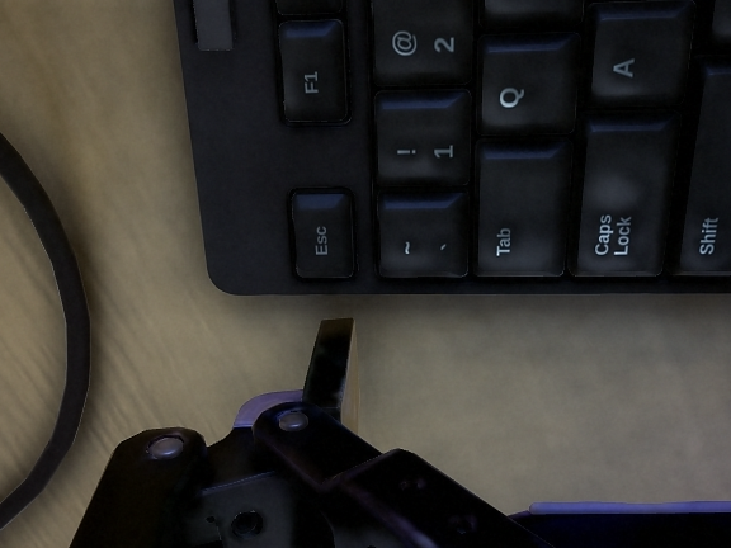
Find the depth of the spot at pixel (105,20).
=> It's roughly 15.1 cm from the lens.
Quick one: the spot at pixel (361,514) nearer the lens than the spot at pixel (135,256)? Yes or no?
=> Yes
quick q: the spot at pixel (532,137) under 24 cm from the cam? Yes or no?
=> Yes
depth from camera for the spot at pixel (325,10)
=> 12.8 cm or so.
